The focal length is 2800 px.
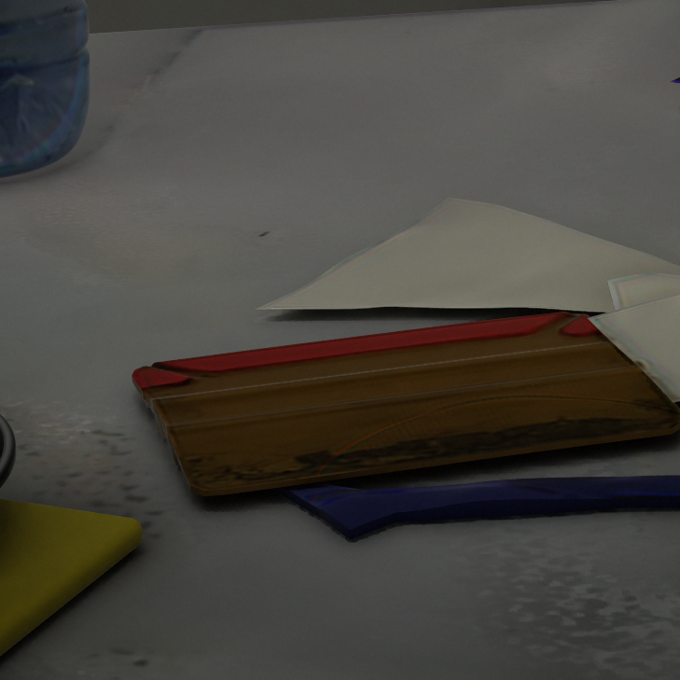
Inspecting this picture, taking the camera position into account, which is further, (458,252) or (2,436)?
(458,252)

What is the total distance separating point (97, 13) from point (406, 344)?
5.072 ft

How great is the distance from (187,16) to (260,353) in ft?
5.06

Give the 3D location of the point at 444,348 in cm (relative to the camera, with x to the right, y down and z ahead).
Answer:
(2.3, 0.2, 61.1)

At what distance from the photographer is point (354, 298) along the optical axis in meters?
0.65

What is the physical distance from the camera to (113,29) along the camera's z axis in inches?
83.88

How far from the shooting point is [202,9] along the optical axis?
2.13 m

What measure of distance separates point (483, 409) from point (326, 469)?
0.04 meters

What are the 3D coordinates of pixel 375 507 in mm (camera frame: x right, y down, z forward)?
(7, 32, 536)

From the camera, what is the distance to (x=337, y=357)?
60.7cm

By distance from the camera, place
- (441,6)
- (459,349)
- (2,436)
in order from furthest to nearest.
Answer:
(441,6) → (459,349) → (2,436)

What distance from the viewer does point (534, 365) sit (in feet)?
1.95

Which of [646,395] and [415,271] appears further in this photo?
[415,271]

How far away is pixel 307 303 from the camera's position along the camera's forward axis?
650 millimetres

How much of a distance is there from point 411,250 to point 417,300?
0.068 feet

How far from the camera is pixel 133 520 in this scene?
52.8cm

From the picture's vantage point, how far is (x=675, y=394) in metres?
0.57
